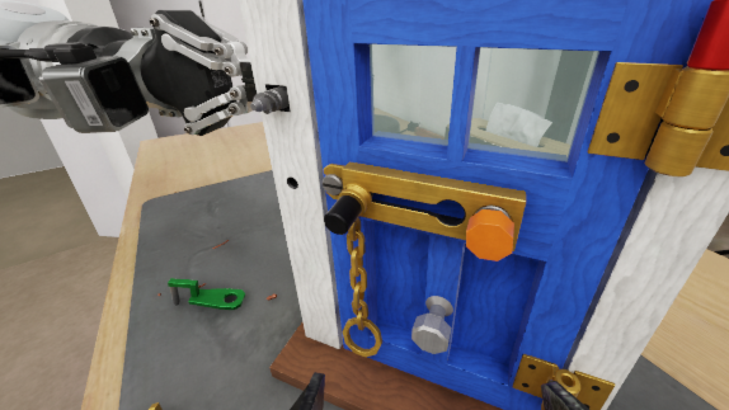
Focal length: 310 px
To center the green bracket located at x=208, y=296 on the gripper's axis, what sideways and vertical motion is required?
left by 20.8 cm, down by 11.0 cm
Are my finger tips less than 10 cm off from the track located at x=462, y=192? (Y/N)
Y
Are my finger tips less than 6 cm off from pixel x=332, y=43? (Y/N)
N
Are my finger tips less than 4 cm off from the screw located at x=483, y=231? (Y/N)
N
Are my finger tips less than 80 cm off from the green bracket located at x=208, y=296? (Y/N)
Y
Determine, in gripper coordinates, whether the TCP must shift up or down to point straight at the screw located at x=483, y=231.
up
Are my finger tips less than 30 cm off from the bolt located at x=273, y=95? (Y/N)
Y
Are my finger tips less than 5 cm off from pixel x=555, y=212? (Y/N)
N
